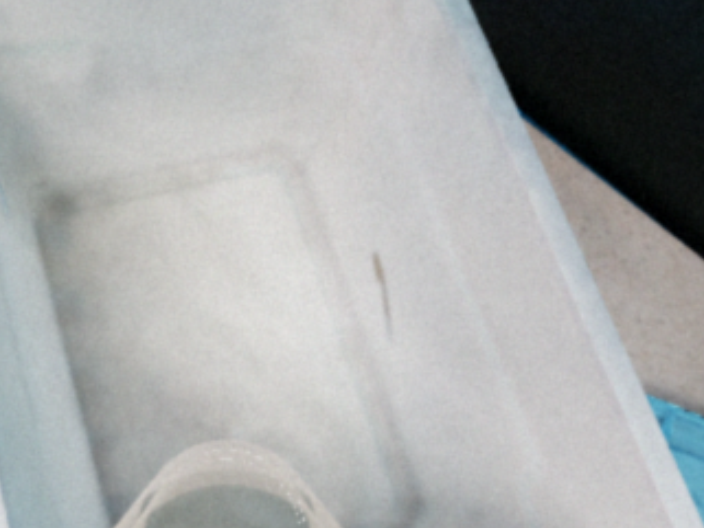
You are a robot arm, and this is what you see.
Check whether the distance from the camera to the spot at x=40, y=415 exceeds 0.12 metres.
yes
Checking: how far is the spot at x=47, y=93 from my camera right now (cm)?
The depth is 24.2 centimetres.
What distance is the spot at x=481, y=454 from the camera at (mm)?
It's about 290 millimetres away.
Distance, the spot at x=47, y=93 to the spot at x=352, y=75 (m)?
About 0.166 metres.
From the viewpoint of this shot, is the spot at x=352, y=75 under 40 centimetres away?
yes
